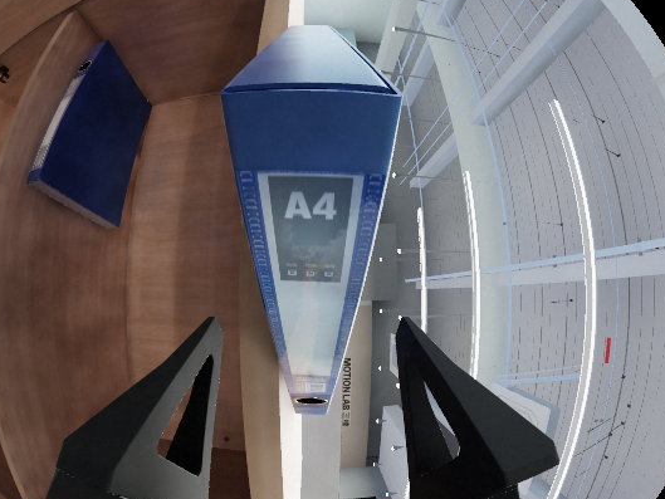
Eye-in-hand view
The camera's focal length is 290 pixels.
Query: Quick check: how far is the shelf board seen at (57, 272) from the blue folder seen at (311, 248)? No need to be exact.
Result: Looks like 20 inches.
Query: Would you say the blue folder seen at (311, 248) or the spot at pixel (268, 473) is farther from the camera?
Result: The spot at pixel (268, 473) lies farther out.
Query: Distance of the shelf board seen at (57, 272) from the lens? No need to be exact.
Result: Close to 13 inches.
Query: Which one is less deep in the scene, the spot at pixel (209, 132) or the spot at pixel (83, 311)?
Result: I'd say the spot at pixel (83, 311).
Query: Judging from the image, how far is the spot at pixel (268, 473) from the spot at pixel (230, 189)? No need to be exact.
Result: Close to 22 inches.
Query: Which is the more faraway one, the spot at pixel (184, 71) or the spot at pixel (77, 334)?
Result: I'd go with the spot at pixel (184, 71).
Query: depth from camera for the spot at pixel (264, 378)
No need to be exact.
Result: Maybe 6 inches.
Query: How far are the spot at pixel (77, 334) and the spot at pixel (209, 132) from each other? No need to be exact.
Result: ~21 inches
